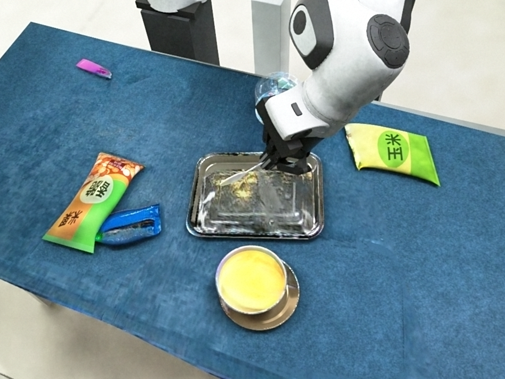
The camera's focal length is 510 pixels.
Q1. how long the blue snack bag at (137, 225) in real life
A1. 4.9 in

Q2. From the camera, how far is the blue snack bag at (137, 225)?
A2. 38.4 in

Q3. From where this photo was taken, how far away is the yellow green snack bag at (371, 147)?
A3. 39.6 in

